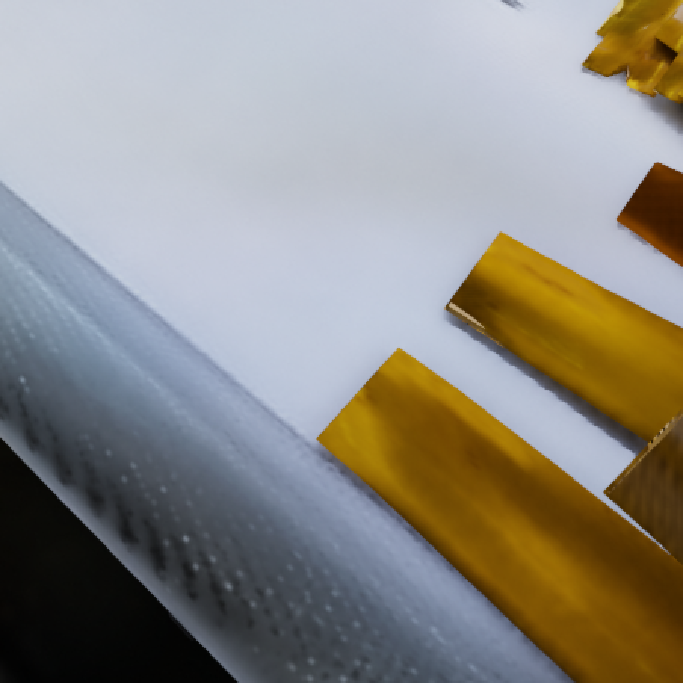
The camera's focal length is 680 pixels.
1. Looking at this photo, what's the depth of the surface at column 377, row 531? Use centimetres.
approx. 14.1 centimetres
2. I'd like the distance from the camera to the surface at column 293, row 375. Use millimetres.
approx. 161 millimetres
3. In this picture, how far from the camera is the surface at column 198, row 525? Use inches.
approx. 5.6 inches
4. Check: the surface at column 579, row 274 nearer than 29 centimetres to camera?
yes
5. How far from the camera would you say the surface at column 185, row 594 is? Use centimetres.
approx. 14.4 centimetres
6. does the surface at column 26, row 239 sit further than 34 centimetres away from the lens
no
